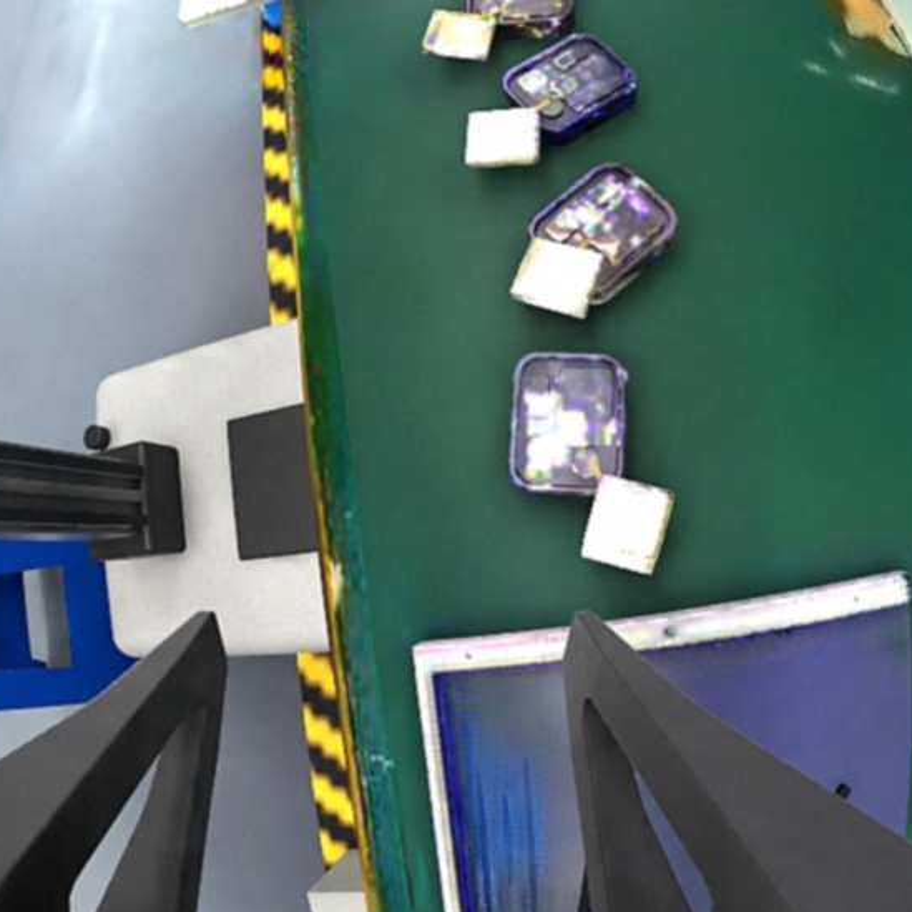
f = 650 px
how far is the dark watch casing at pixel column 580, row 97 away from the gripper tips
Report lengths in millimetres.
The fingertips are 222 millimeters from the dark watch casing at pixel column 580, row 97.
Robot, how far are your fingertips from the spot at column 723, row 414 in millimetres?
About 158 millimeters.
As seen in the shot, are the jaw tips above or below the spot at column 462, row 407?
The jaw tips appear below the spot at column 462, row 407 in the shot.
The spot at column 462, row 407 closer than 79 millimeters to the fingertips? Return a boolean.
false
